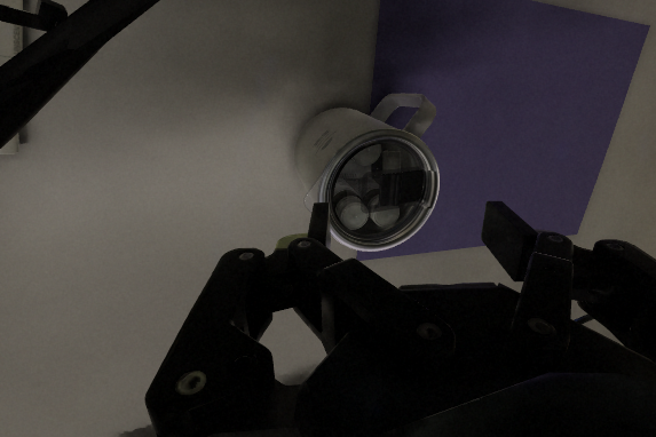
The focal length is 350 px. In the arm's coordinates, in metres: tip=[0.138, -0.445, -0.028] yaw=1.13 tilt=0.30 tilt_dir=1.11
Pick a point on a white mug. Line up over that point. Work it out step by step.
White mug: pixel (318, 152)
Going straight down, the gripper lands at: (365, 179)
Offset right in the image ≈ -0.025 m
Offset up in the image ≈ 0.014 m
Image right, in the arm's axes = (cos(yaw), sin(yaw)) = (cos(1.13), sin(1.13)) = (0.427, 0.904)
Image up, in the arm's axes = (-sin(yaw), cos(yaw)) = (-0.904, 0.427)
Move = offset right × image right + offset up × image up = -0.025 × (0.427, 0.904) + 0.014 × (-0.904, 0.427) = (-0.023, -0.017) m
New position = tip + move = (0.138, -0.445) + (-0.023, -0.017) = (0.115, -0.462) m
Length of the move = √((-0.023)² + (-0.017)²) = 0.029 m
Lined up before moving (within 0.02 m)? 0.029 ≥ 0.02, so no
